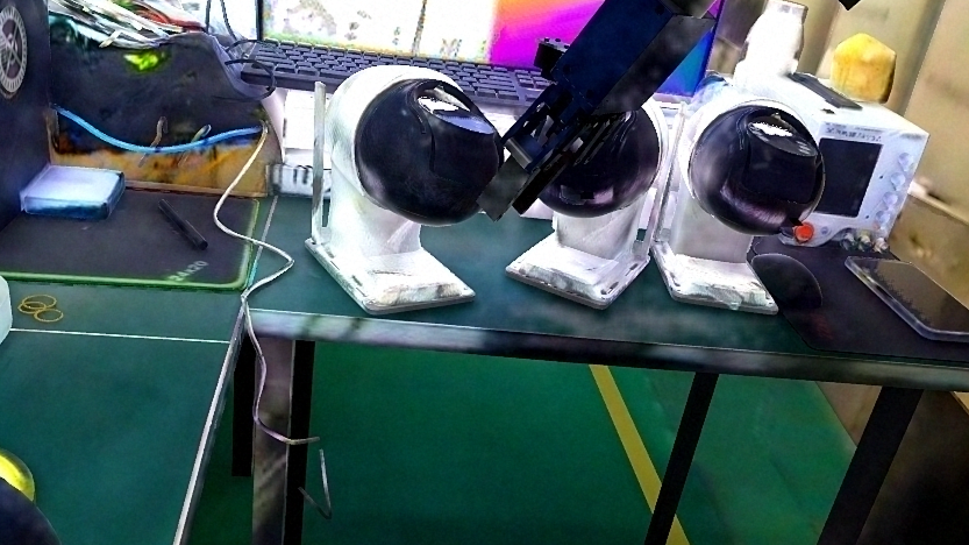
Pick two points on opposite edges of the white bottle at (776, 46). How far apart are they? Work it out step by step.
True size ~ 7.0 cm
Endpoints: (746, 36), (800, 54)
Size in pixels = sqrt((800 - 746)**2 + (54 - 36)**2) = 57 px
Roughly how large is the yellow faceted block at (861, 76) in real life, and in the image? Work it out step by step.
True size ~ 7.1 cm
Endpoints: (857, 99), (869, 36)
Size in pixels = sqrt((869 - 857)**2 + (99 - 36)**2) = 64 px
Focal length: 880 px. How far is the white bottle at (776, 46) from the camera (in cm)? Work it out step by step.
Distance from the camera = focal length * true size / size in pixels = 880 * 7.0 / 57 = 108.1 cm
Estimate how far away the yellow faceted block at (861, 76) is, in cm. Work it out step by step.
Distance from the camera = focal length * true size / size in pixels = 880 * 7.1 / 64 = 97.6 cm
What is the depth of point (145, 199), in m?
0.836
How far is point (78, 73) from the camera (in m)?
0.840
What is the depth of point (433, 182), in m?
0.637
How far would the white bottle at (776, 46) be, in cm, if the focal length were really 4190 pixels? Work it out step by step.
Distance from the camera = focal length * true size / size in pixels = 4190 * 7.0 / 57 = 514.6 cm
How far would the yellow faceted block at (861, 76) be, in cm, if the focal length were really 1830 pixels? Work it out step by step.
Distance from the camera = focal length * true size / size in pixels = 1830 * 7.1 / 64 = 203.0 cm
